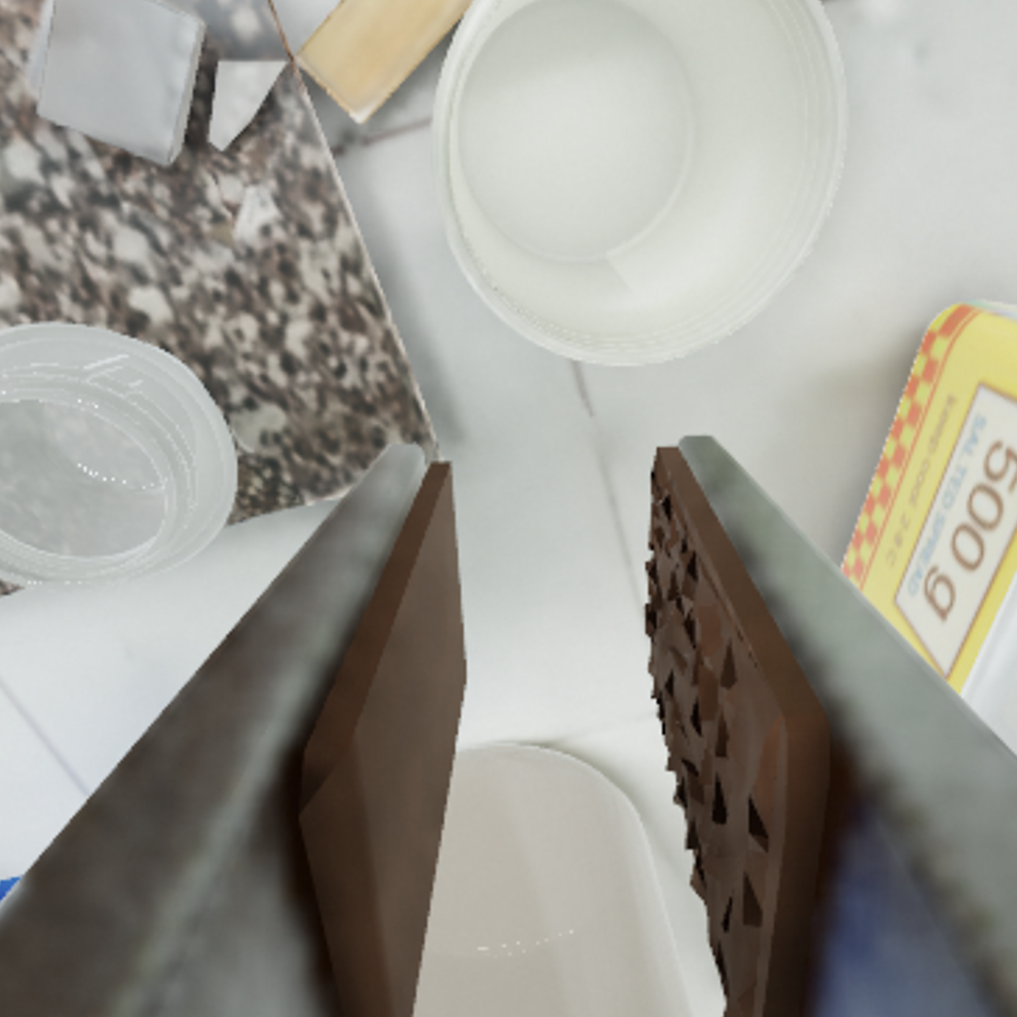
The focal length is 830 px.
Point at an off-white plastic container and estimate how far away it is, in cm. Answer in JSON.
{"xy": [663, 124], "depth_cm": 16.1}
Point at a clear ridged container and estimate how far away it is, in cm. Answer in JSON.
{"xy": [46, 454], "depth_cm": 16.0}
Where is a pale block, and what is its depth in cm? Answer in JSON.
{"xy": [342, 51], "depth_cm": 13.6}
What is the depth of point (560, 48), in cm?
15.3
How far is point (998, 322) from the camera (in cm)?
16.5
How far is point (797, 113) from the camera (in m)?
0.121
